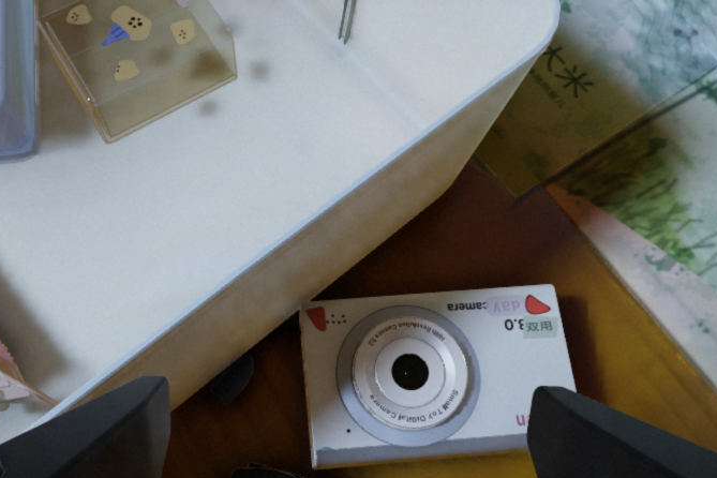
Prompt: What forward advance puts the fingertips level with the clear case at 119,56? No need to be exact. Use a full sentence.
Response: The forward distance from the fingertips along the gripper's pointing direction to the clear case at 119,56 is 7 inches.

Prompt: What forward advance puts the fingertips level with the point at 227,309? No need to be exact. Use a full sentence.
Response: The forward distance from the fingertips along the gripper's pointing direction to the point at 227,309 is 3 inches.

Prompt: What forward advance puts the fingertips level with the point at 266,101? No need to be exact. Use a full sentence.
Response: The forward distance from the fingertips along the gripper's pointing direction to the point at 266,101 is 8 inches.

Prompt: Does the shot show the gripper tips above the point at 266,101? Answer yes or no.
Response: No.

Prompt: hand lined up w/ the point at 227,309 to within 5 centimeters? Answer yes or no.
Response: Yes

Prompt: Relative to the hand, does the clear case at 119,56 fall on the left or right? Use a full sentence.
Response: The lateral correction needed for the clear case at 119,56 is to the left.

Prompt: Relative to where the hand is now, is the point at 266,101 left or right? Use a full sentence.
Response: Relative to the gripper, the point at 266,101 is on the left.

